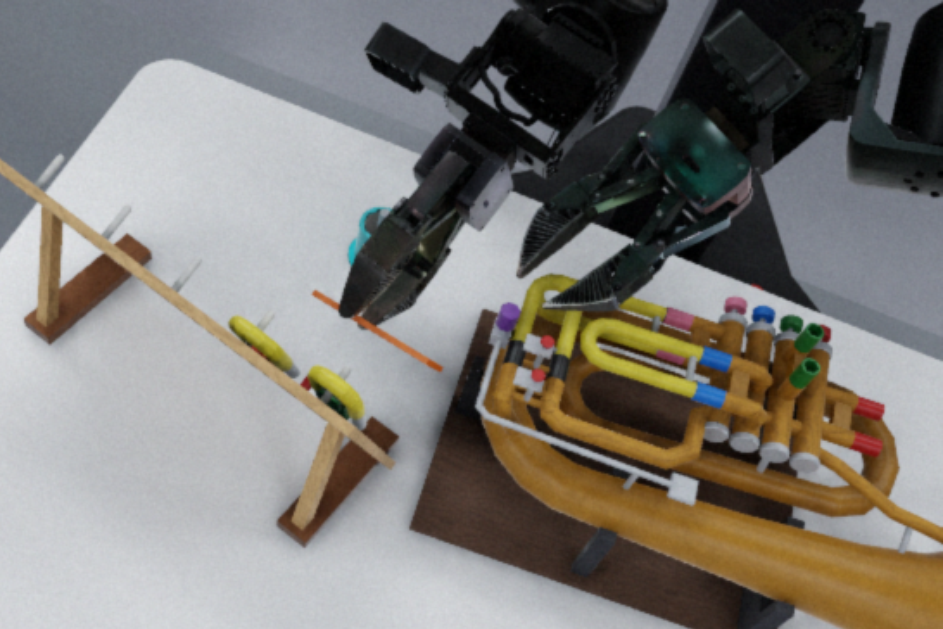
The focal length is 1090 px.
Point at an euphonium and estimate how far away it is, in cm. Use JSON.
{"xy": [860, 602], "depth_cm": 79.6}
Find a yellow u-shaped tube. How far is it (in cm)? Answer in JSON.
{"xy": [261, 343], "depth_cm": 74.3}
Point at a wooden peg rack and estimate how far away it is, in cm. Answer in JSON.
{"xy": [56, 315], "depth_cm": 93.9}
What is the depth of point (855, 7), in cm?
124.1
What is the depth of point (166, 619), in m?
0.835
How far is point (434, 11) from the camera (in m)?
2.353
